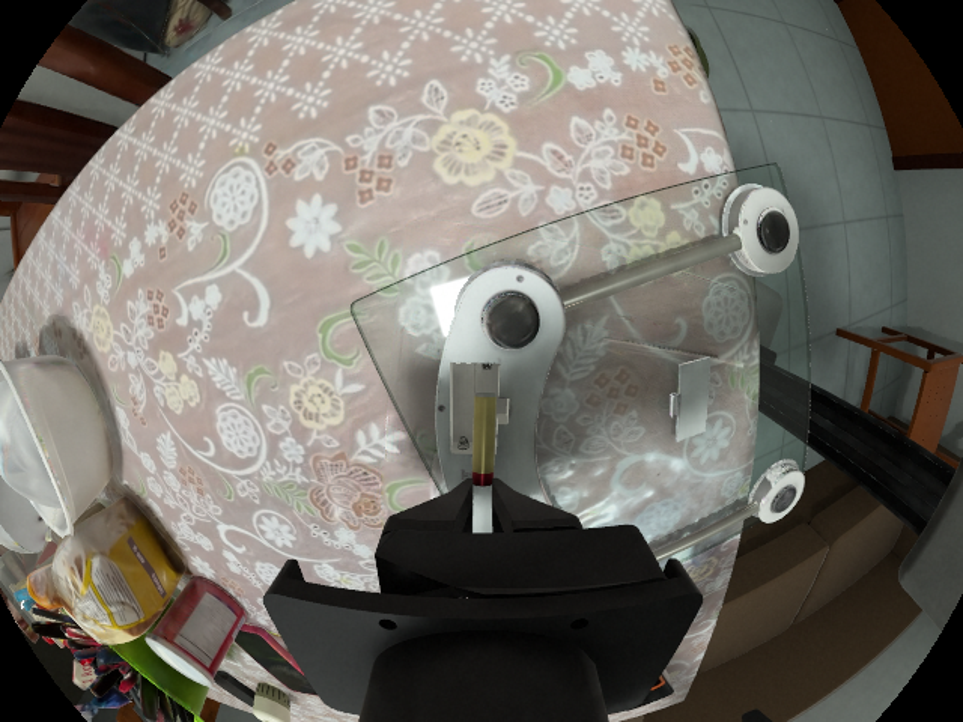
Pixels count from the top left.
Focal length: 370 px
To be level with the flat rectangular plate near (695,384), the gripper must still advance 0.027 m.
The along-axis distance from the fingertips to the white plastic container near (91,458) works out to 0.006 m.
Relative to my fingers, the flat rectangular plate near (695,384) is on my right.
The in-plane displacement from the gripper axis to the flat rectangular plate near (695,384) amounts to 0.121 m to the right and 0.043 m up.
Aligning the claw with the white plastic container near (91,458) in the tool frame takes 0.333 m to the left and 0.024 m down.
